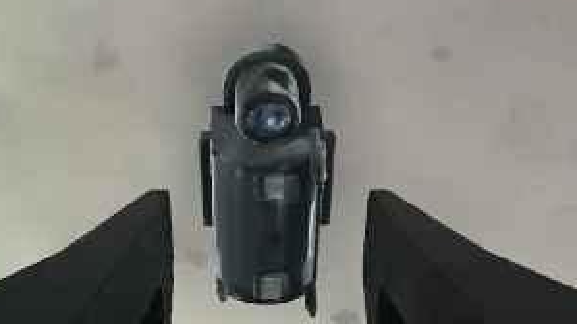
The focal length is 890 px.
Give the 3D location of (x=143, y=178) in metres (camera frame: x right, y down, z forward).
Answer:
(-0.022, 0.002, 0.133)

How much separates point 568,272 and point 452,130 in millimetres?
37

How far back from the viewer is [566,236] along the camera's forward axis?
0.473 ft

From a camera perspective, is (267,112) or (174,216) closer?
(267,112)

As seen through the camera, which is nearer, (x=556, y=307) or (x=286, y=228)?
(x=556, y=307)

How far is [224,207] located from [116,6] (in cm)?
3.0

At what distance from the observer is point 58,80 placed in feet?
0.40

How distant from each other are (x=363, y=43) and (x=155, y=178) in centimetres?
3.8

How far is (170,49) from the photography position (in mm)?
120

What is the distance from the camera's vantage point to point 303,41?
12.1 centimetres

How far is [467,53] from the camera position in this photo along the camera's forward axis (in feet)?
0.40

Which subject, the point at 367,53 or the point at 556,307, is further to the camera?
the point at 367,53

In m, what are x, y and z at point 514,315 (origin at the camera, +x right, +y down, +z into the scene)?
(0.018, 0.012, 0.070)

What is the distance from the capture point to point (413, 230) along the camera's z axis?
97 millimetres

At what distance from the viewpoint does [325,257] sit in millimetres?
145

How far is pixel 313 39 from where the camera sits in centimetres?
12.0
